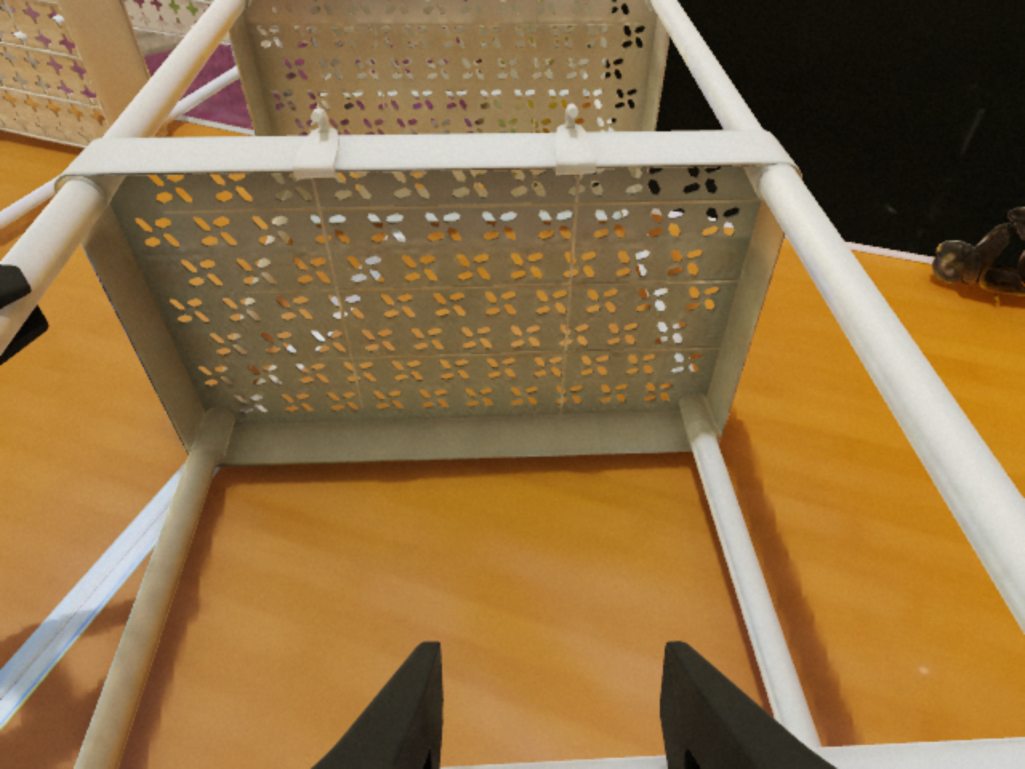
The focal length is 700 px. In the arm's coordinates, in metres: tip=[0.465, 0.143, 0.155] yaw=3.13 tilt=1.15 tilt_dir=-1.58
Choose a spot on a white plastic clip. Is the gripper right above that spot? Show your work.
White plastic clip: pixel (577, 146)
Going straight down, the gripper lands: below the image
Offset right in the image ≈ 0.020 m
Offset up in the image ≈ 0.239 m
Image right, in the arm's axes = (cos(yaw), sin(yaw)) = (cos(3.13), sin(3.13)) = (-1.000, 0.012)
Image up, in the arm's axes = (-sin(yaw), cos(yaw)) = (-0.012, -1.000)
Move = offset right * image right + offset up * image up = 0.020 * (-1.000, 0.012) + 0.239 * (-0.012, -1.000) = (-0.023, -0.239) m
New position = tip + move = (0.465, 0.143) + (-0.023, -0.239) = (0.442, -0.096) m
Distance to move = sqrt((-0.023)^2 + (-0.239)^2) = 0.240 m
Lined up (within 0.02 m)? 0.240 >= 0.02, so no
